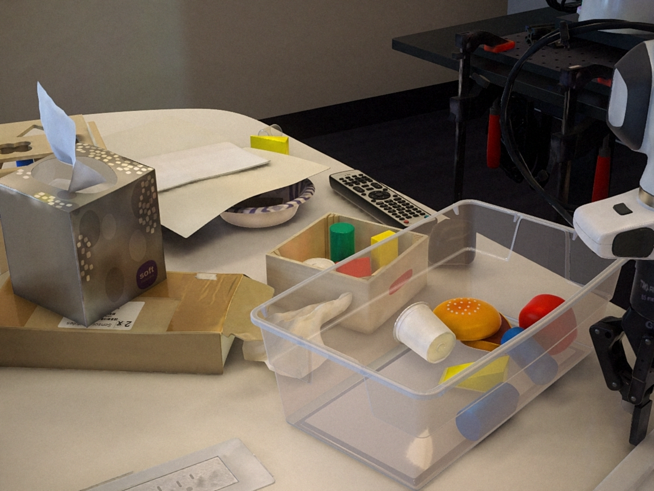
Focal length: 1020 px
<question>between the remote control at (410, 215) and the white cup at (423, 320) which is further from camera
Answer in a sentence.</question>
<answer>Between the remote control at (410, 215) and the white cup at (423, 320), the object deeper in the scene is the remote control.</answer>
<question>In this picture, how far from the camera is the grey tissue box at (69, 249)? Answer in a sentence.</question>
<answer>Looking through the camera, the grey tissue box at (69, 249) is about 0.95 meters away.</answer>
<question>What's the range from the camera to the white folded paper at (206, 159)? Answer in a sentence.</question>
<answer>From the viewpoint of this photo, the white folded paper at (206, 159) is 1.40 meters away.</answer>
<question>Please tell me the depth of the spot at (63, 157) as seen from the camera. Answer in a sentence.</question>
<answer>The spot at (63, 157) appears at a camera distance of 1.00 meters.</answer>
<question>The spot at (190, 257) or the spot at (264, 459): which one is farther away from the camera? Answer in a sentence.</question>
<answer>Of the spot at (190, 257) and the spot at (264, 459), the one sitting further away is the spot at (190, 257).</answer>
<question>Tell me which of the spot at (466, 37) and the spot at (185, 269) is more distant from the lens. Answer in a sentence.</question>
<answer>Checking the spot at (466, 37) against the spot at (185, 269), the farther from the camera turns out to be the spot at (466, 37).</answer>
